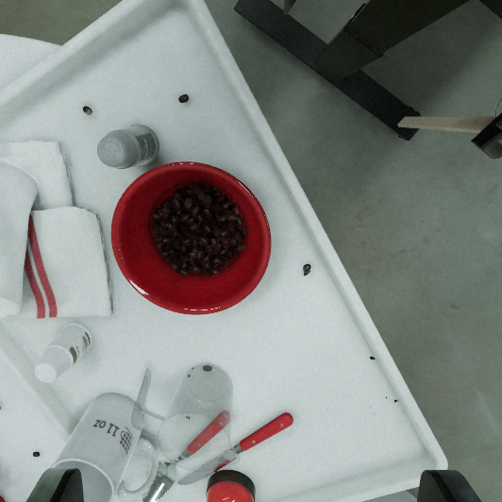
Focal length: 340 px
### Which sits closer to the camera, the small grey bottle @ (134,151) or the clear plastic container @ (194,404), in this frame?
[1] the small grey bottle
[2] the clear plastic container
1

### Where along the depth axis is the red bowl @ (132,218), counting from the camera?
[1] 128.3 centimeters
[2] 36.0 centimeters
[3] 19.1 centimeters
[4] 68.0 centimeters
2

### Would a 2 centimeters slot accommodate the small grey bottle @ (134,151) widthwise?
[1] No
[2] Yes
1

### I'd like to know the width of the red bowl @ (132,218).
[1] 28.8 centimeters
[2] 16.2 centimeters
2

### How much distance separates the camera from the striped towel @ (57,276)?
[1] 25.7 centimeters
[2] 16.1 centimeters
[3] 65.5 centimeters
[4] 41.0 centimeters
4

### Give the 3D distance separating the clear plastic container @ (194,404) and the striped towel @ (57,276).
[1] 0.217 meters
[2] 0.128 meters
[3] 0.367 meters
1

